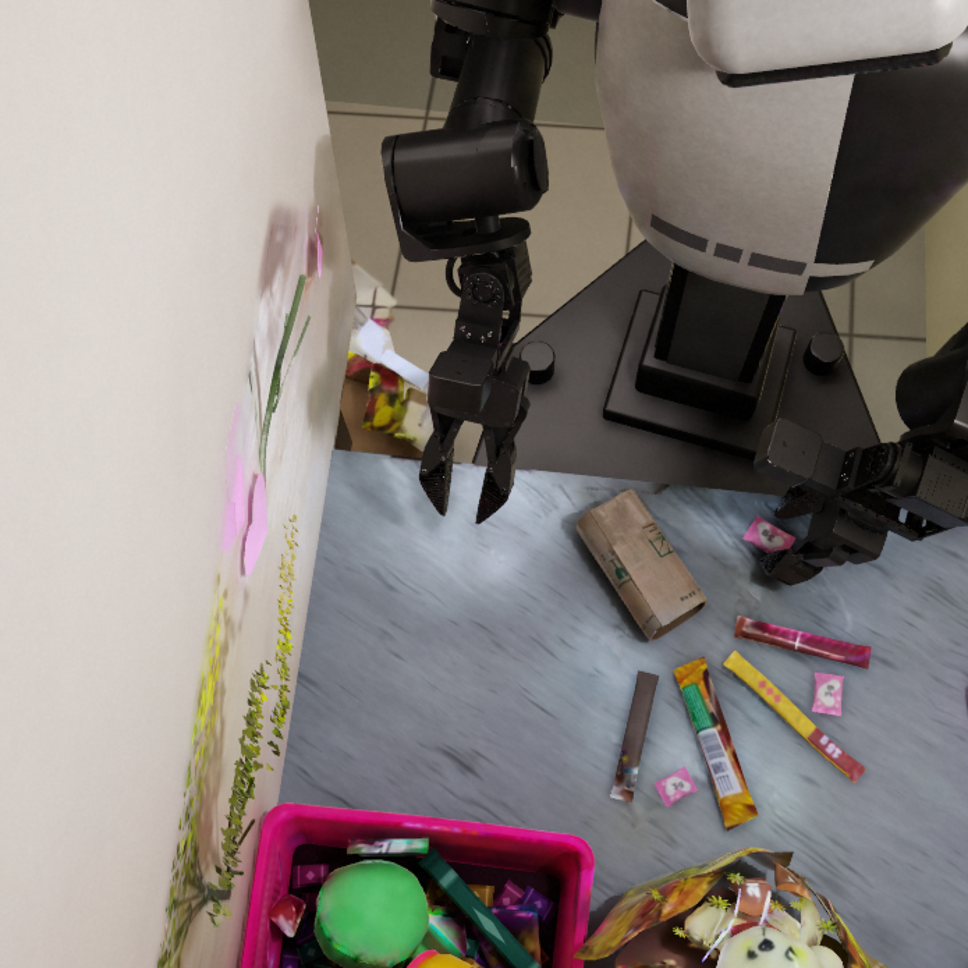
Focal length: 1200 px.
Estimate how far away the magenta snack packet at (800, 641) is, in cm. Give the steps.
Real span ≈ 13.9 cm
Edges: (735, 626), (870, 658)
Span in pixels = √((870 - 735)² + (658 - 626)²) = 139 px
Depth = focal length · real span / span in pixels = 1200 · 13.9 / 139 = 120.0 cm
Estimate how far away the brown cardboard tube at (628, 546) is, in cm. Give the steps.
Real span ≈ 14.7 cm
Edges: (601, 505), (680, 623)
Span in pixels = √((680 - 601)² + (623 - 505)²) = 142 px
Depth = focal length · real span / span in pixels = 1200 · 14.7 / 142 = 124.2 cm
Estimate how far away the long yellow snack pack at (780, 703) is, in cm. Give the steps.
Real span ≈ 16.9 cm
Edges: (728, 657), (860, 776)
Span in pixels = √((860 - 728)² + (776 - 657)²) = 178 px
Depth = focal length · real span / span in pixels = 1200 · 16.9 / 178 = 113.9 cm
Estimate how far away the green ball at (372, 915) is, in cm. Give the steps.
Real span ≈ 9.8 cm
Edges: (317, 911), (428, 921)
Span in pixels = √((428 - 317)² + (921 - 911)²) = 111 px
Depth = focal length · real span / span in pixels = 1200 · 9.8 / 111 = 105.9 cm
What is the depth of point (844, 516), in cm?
108.5
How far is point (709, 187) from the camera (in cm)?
89.5
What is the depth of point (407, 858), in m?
1.131
